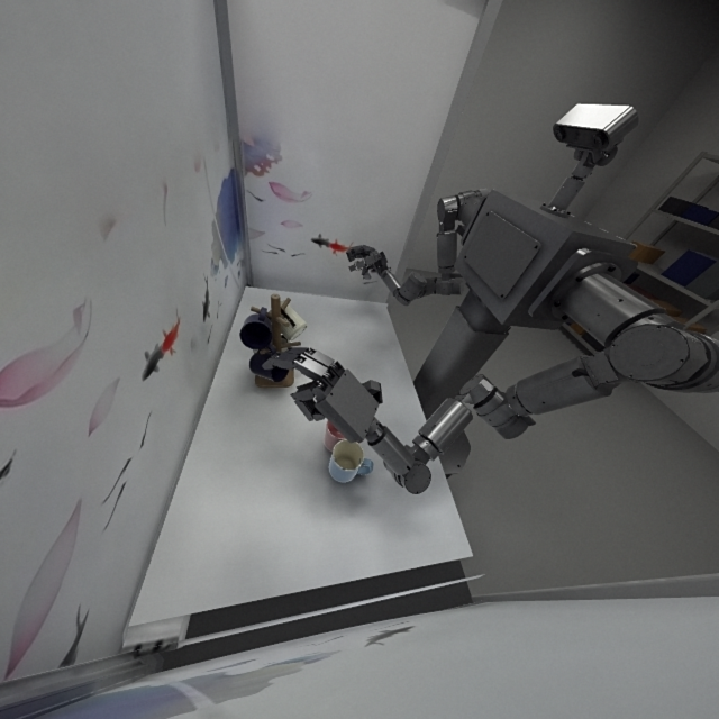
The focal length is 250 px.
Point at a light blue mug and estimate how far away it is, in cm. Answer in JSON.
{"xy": [339, 469], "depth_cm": 60.9}
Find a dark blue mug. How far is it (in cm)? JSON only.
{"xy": [256, 331], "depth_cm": 75.5}
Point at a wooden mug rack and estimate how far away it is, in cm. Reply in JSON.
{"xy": [278, 321], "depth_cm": 69.1}
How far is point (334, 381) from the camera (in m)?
0.454
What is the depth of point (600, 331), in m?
0.458
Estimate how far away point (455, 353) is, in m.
0.829
